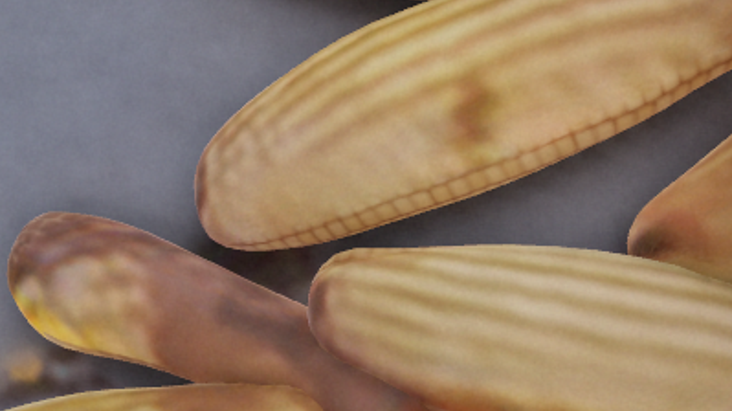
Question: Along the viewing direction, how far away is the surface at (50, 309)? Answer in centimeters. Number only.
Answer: 31.1

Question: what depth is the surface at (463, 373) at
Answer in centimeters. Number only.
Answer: 28.9

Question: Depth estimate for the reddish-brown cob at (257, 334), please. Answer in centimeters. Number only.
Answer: 30.4

